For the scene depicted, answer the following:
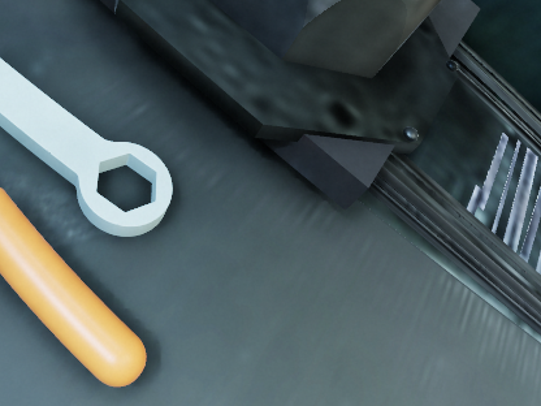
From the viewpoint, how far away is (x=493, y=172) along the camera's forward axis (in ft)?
1.065

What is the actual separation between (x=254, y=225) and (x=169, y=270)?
45 mm

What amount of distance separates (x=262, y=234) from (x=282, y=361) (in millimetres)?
56

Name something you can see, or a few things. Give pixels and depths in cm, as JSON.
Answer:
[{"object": "toy screwdriver", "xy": [121, 357], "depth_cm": 15.1}]

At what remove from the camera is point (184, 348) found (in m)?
0.182

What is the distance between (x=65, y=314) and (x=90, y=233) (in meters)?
0.044

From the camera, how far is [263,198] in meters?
0.232

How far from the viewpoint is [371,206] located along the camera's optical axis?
260mm

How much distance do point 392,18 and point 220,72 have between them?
0.262ft

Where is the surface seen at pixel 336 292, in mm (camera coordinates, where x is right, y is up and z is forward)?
(28, -39, 222)

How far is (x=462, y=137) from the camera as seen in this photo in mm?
331

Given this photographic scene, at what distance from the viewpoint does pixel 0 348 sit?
15.3 cm

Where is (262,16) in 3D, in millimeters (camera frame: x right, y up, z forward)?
(-6, 82, 217)

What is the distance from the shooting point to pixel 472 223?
0.841ft

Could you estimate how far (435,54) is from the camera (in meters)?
0.292
